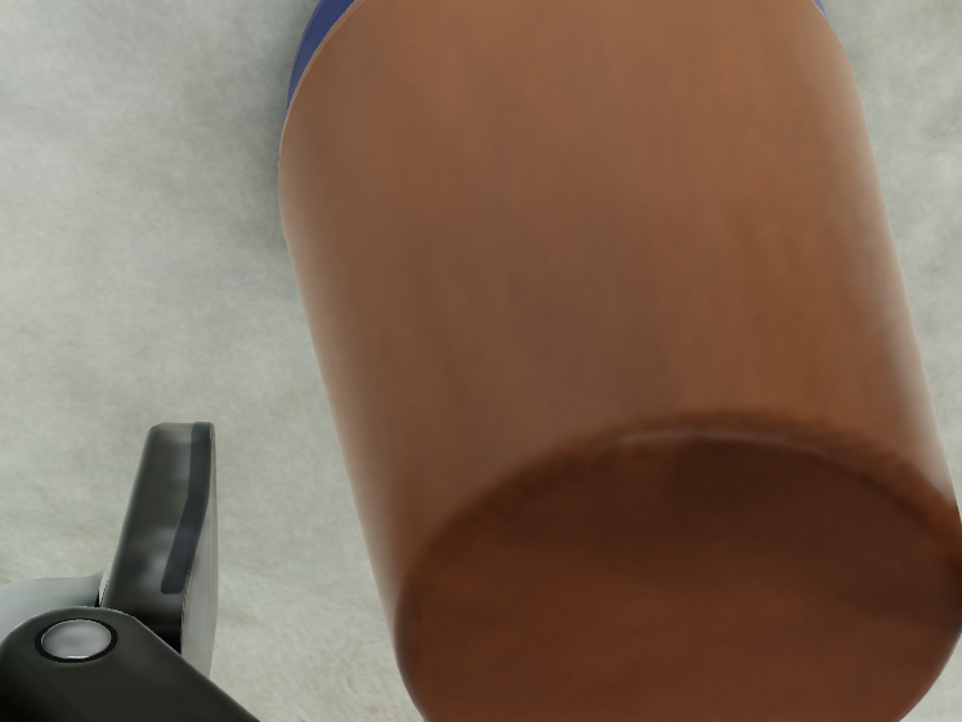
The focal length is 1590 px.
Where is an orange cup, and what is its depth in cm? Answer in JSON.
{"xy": [750, 471], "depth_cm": 13.5}
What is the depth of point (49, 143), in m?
0.229
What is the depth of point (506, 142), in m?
0.164
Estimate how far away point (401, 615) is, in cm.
14.6
